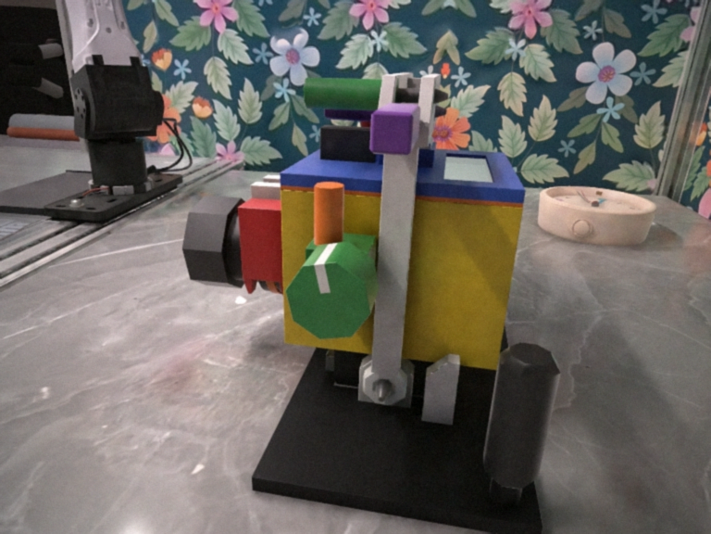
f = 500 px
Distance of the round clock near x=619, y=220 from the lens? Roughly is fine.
About 53 centimeters.
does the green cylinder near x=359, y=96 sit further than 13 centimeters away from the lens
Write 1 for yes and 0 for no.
1
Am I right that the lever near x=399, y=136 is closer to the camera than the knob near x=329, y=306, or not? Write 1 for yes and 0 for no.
1
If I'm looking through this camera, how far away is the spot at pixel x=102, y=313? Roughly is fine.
About 37 centimeters.
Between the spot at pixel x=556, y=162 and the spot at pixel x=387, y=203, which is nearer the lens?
The spot at pixel x=387, y=203.
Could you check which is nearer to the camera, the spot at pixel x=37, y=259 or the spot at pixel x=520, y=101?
The spot at pixel x=37, y=259.
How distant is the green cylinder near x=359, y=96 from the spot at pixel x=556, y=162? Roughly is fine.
About 74 centimeters.
